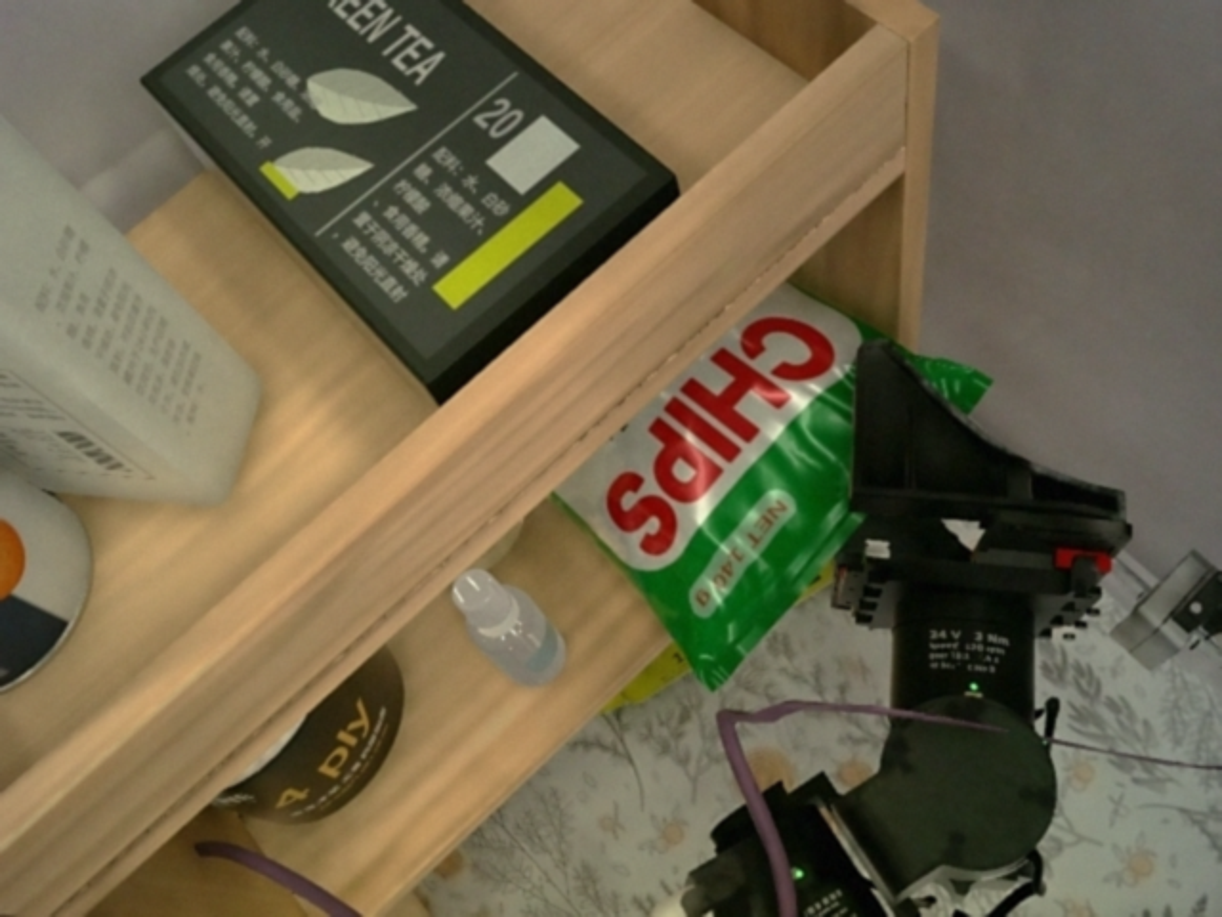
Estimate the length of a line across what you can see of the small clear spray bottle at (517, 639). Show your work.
True span ≈ 3.1 cm
Endpoints: (494, 663), (543, 614)
Span in pixels = √((543 - 494)² + (663 - 614)²) = 69 px
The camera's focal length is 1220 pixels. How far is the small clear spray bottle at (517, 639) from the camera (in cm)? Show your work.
Distance = focal length × true span / span in pixels = 1220 × 3.1 / 69 = 54.8 cm
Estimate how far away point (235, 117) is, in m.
0.415
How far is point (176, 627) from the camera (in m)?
0.397
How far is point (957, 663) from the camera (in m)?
0.476
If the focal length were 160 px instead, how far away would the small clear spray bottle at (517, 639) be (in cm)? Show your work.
Distance = focal length × true span / span in pixels = 160 × 3.1 / 69 = 7.2 cm
